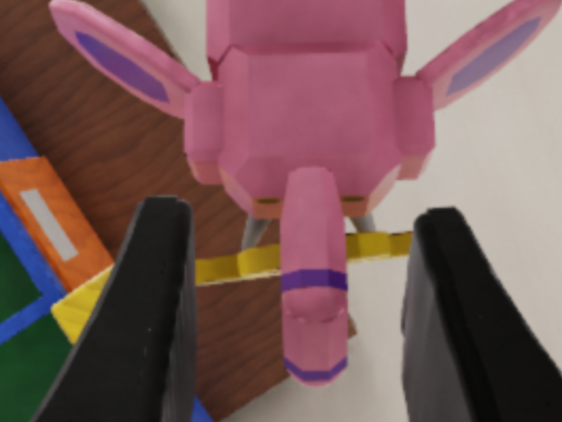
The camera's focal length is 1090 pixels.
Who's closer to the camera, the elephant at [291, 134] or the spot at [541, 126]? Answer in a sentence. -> Measured from the camera, the closer of the elephant at [291, 134] and the spot at [541, 126] is the elephant at [291, 134].
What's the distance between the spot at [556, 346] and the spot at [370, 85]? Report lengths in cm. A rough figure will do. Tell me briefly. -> Straight-line distance, the spot at [556, 346] to the spot at [370, 85]: 18cm.
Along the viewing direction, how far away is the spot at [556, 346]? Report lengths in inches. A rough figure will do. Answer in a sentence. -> The spot at [556, 346] is at a depth of 13in.
